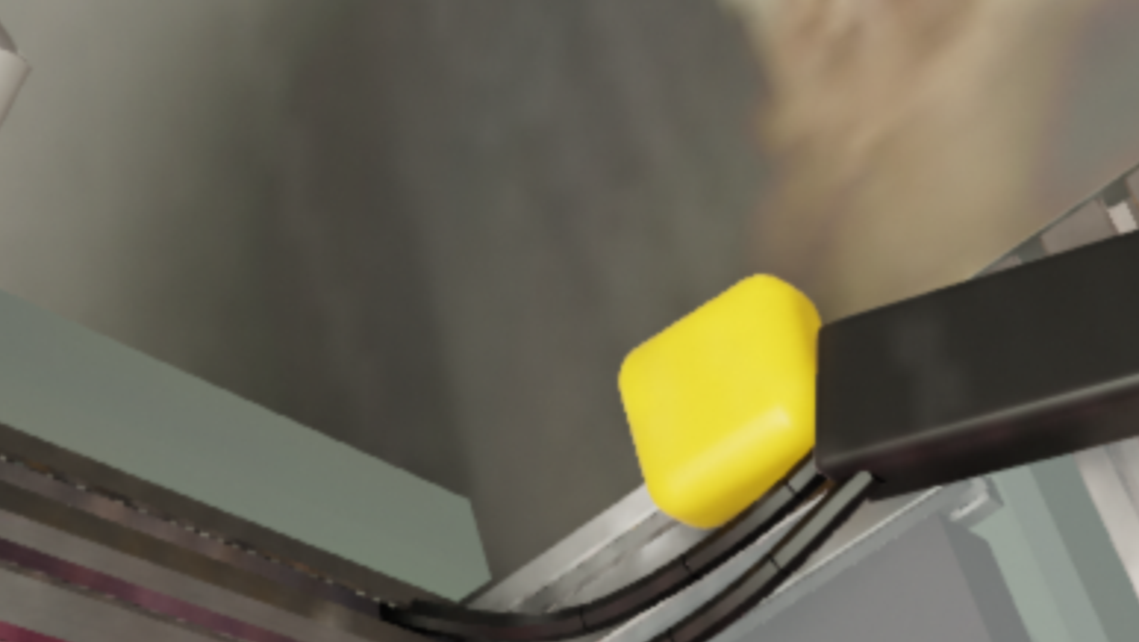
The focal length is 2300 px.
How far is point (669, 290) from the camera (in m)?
0.753
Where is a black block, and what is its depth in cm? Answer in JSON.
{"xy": [1034, 387], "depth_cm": 60.8}
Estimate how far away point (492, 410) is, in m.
0.779
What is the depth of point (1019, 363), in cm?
61.4
